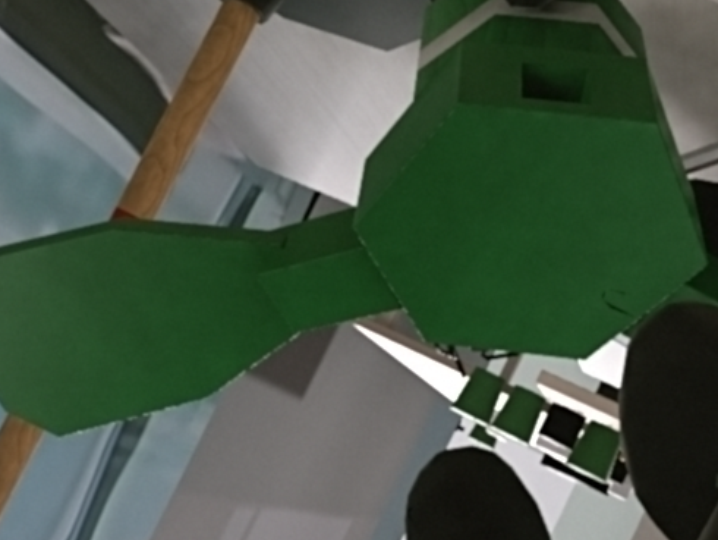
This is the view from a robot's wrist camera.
> Need the farther of the fan blade at x=85, y=292 and the fan motor at x=525, y=141 from the camera.
fan blade
> Need the farther of the surface at x=542, y=376 and the surface at x=35, y=395 from the camera.
surface at x=542, y=376
> Need the farther of the surface at x=616, y=101 and the surface at x=24, y=360 from the camera.
surface at x=24, y=360
> Need the farther of the surface at x=435, y=533 and the surface at x=116, y=393 from the camera.
surface at x=116, y=393
> Range to the surface at x=220, y=115 (centimeters)? Digits only.
85.6
> What's the length of the vector from the surface at x=616, y=101 to the fan blade at x=85, y=292 (centimeters)? Digits only.
9.0
